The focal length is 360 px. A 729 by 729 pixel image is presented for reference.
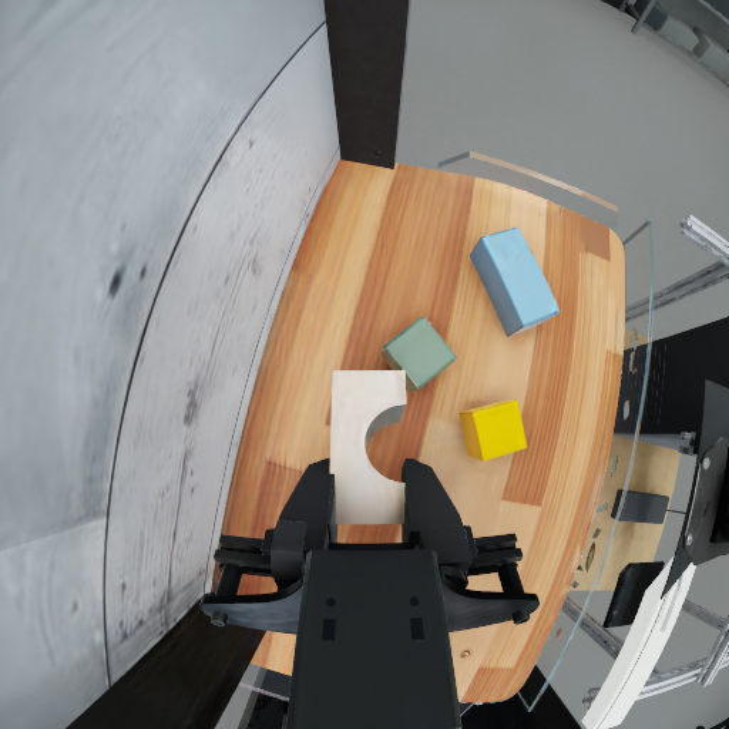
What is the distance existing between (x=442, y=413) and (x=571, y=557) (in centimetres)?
14.6

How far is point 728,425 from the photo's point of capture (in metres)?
0.19

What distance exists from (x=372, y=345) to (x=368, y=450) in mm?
64

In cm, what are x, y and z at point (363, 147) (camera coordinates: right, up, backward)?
(-0.1, 15.4, -22.1)

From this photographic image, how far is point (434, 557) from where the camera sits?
6.9 centimetres

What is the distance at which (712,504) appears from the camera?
179 mm

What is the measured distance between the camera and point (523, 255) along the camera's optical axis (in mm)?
197

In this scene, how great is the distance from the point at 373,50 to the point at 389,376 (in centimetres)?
17.0

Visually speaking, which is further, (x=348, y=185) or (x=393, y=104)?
(x=348, y=185)

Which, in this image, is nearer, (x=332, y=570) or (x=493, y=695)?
(x=332, y=570)

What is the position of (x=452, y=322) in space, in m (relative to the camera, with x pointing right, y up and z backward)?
(0.056, 0.027, -0.221)

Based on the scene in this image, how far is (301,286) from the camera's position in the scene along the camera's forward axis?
226mm

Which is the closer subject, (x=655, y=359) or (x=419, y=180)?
(x=419, y=180)

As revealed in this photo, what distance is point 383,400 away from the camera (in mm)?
139

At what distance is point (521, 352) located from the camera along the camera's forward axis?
0.22 metres

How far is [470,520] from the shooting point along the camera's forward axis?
203mm

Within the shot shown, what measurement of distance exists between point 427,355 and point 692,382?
0.47 m
